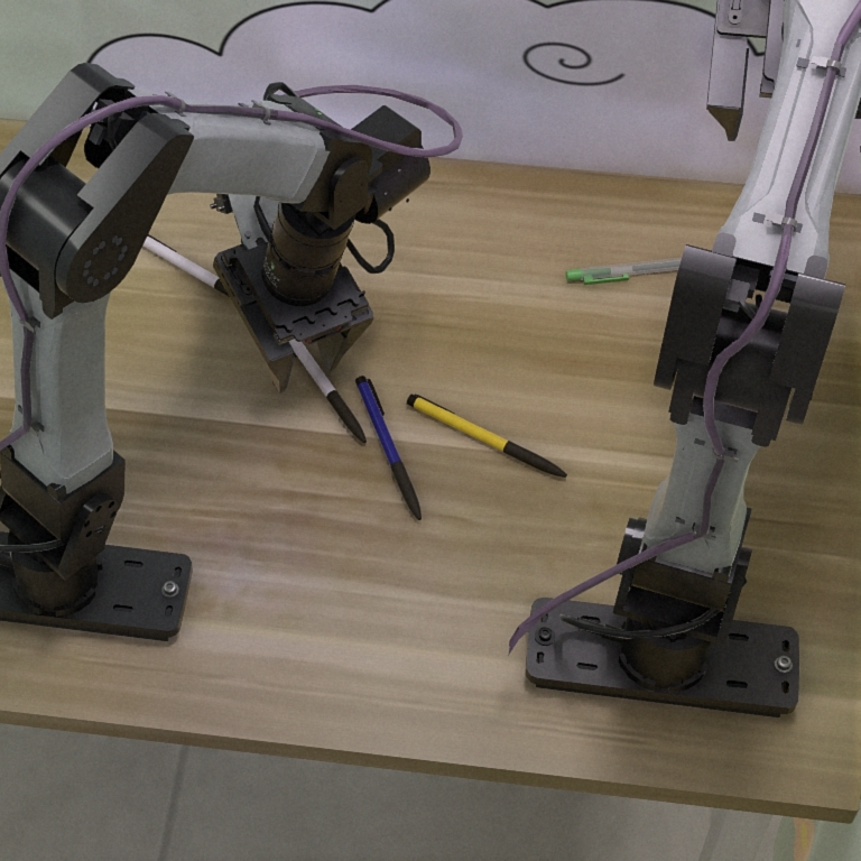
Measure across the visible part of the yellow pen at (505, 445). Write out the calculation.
True size ≈ 14.6 cm
Edges: (407, 396), (566, 476)
Size in pixels = √((566 - 407)² + (476 - 396)²) = 178 px
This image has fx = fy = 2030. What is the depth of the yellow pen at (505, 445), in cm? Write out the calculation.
Depth = focal length × true size / size in pixels = 2030 × 14.6 / 178 = 166.5 cm
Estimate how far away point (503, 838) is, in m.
2.244
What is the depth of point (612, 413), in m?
1.666
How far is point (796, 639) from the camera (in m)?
1.516
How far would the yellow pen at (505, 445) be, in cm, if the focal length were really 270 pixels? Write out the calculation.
Depth = focal length × true size / size in pixels = 270 × 14.6 / 178 = 22.1 cm
